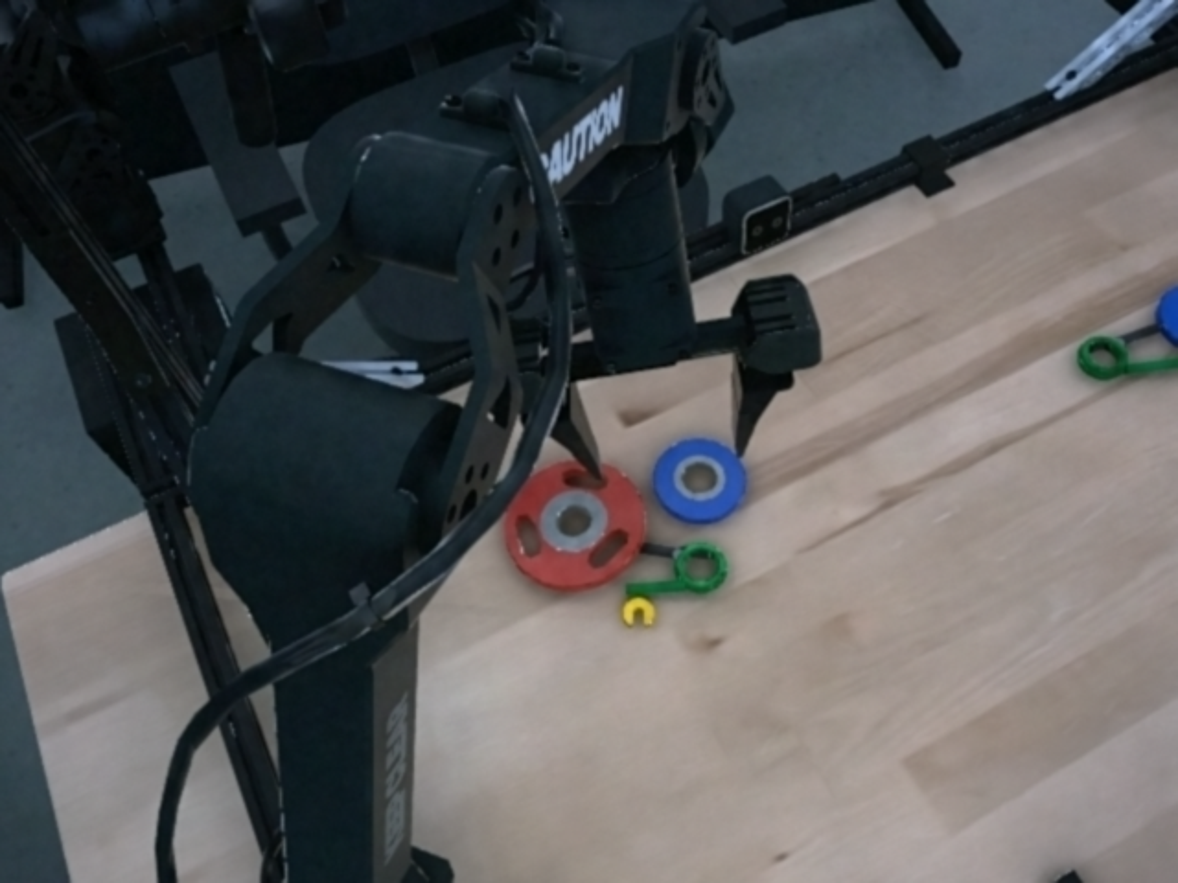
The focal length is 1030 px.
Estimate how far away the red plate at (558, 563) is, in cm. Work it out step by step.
Actual size ≈ 9.6 cm
Edges: (504, 526), (646, 526)
Apparent size = 646 - 504 = 142 px
Depth = focal length · actual size / apparent size = 1030 · 9.6 / 142 = 69.6 cm
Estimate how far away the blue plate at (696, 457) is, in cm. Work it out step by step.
Actual size ≈ 6.3 cm
Edges: (653, 481), (746, 481)
Apparent size = 746 - 653 = 93 px
Depth = focal length · actual size / apparent size = 1030 · 6.3 / 93 = 69.8 cm
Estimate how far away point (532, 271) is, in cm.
56.8
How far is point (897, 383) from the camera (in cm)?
75.0
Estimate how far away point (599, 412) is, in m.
0.75
